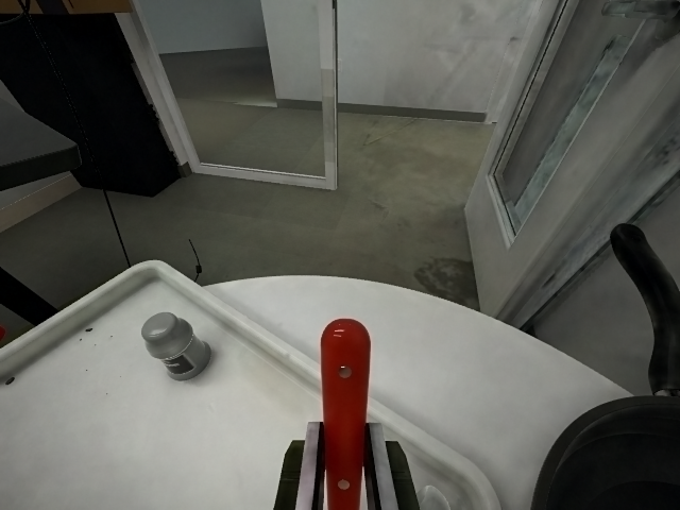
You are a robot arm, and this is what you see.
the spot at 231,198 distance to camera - 184.4 cm
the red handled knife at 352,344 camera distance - 9.0 cm
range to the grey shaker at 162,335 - 22.7 cm
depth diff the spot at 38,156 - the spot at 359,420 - 17.4 cm
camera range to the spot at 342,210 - 173.3 cm
